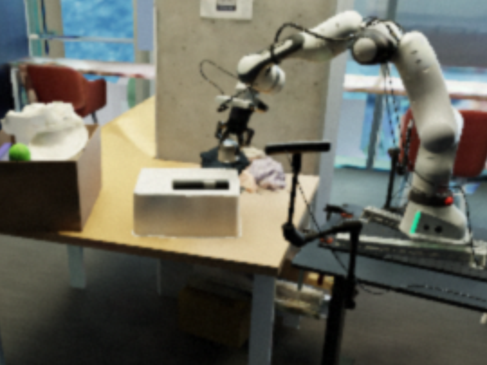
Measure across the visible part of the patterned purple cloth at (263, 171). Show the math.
Physical span ≈ 17.4 cm
Opposite edges: (250, 165), (286, 183)
Span in the image = √((286 − 250)² + (183 − 165)²) = 40 px
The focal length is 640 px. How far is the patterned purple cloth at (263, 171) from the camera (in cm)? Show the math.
Distance = focal length × physical span / span in the image = 640 × 17.4 / 40 = 278.4 cm
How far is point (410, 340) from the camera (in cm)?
297.0
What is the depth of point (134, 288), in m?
3.433
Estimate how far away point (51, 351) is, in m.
2.916
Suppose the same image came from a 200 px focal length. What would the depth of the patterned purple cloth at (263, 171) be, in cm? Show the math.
Distance = focal length × physical span / span in the image = 200 × 17.4 / 40 = 87.0 cm
